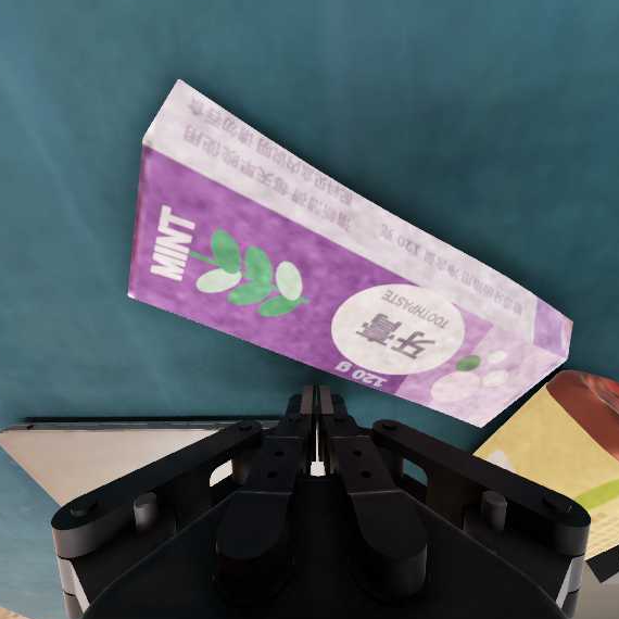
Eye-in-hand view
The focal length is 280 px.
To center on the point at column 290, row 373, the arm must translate left.
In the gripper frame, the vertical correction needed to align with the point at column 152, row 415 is 16 mm down.
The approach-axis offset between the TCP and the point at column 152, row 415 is 24 mm.
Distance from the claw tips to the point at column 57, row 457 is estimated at 168 mm.
